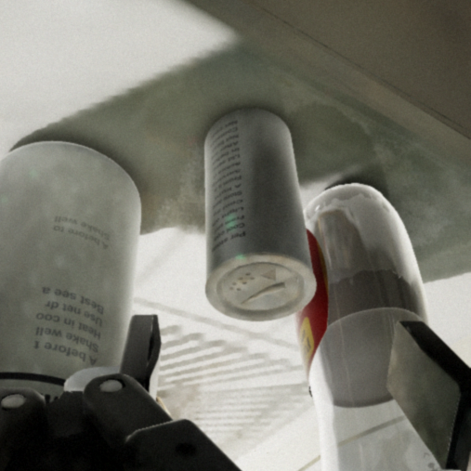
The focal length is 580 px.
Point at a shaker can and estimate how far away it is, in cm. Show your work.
Position in the image: (246, 155)
Endpoints: (259, 109), (261, 321)
Span in pixels = √((261 - 259)² + (321 - 109)²) = 212 px
Actual span ≈ 9.5 cm
Depth = focal length · actual span / span in pixels = 580 · 9.5 / 212 = 26.0 cm
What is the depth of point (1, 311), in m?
0.211
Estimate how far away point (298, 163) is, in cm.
28.4
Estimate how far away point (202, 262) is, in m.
0.342
